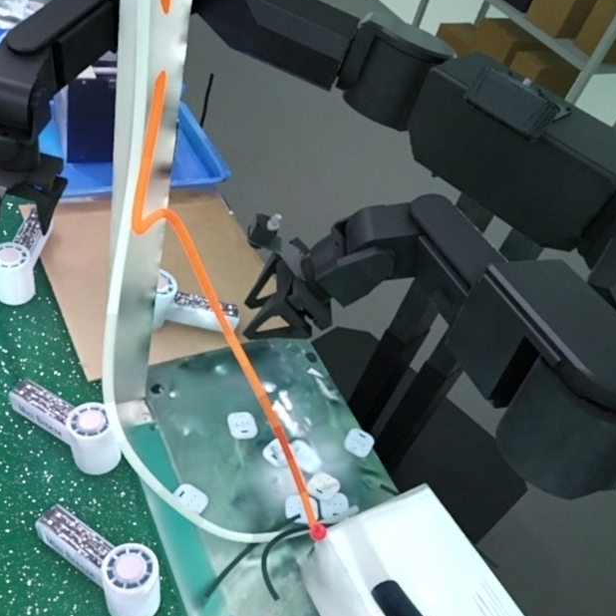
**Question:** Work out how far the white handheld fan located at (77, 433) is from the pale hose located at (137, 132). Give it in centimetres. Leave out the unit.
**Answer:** 32.1

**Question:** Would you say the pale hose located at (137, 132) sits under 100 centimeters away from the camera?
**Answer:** Yep.

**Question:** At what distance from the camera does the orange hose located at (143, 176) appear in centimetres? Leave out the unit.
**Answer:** 47.7

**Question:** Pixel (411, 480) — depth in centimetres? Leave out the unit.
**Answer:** 144.0

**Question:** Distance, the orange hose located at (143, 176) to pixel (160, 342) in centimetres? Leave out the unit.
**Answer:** 39.2

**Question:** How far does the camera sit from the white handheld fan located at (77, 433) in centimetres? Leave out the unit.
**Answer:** 65.7

